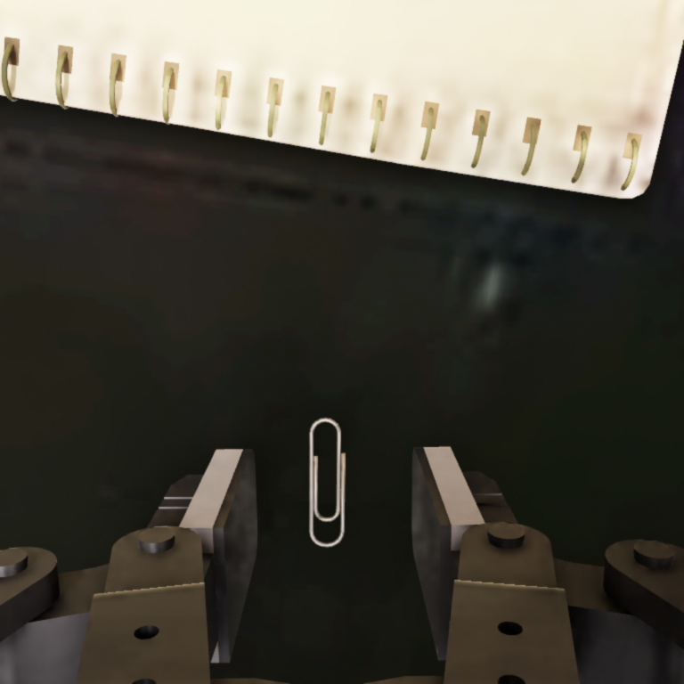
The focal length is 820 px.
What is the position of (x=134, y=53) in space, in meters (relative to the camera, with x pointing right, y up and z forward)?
(-0.036, 0.050, 0.143)

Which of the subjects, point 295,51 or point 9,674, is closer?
point 9,674

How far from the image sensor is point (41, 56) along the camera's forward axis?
0.143m

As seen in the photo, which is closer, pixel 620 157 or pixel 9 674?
pixel 9 674

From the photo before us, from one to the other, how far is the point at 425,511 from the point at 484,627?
55 mm

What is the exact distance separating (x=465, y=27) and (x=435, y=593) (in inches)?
3.75

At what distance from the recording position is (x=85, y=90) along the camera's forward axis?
144 mm

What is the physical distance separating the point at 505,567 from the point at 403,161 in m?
0.075

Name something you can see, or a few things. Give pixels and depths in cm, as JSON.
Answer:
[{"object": "silver paper clip", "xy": [312, 474], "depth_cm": 16.6}]

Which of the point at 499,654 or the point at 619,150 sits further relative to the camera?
the point at 619,150

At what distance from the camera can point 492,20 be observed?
0.143m

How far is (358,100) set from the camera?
0.477 ft

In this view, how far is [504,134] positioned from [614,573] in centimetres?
7.9

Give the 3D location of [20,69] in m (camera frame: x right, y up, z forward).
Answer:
(-0.056, 0.047, 0.143)

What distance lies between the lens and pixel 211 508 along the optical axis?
12.6 cm

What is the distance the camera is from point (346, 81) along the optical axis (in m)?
0.145

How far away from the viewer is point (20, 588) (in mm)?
101

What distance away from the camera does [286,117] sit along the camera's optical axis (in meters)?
0.146
